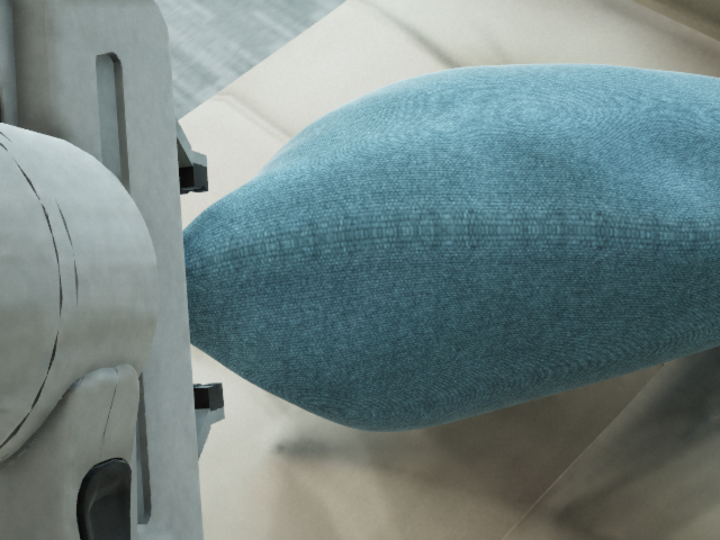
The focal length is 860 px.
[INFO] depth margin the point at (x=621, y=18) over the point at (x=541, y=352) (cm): 47.7
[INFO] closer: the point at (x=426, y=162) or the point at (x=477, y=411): point at (x=426, y=162)
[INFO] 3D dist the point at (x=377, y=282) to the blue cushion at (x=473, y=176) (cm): 6.3
